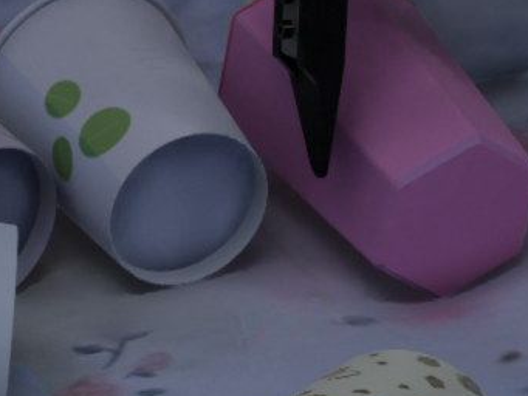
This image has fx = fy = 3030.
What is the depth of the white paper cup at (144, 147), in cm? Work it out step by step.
True size ≈ 10.0 cm
Opposite edges: (31, 4), (233, 259)
Size in the image = √((233 − 31)² + (259 − 4)²) = 325 px
Depth = focal length × true size / size in the image = 3030 × 10.0 / 325 = 93.2 cm
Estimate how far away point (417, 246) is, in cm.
86.5
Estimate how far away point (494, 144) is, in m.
0.86
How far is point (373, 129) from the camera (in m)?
0.87
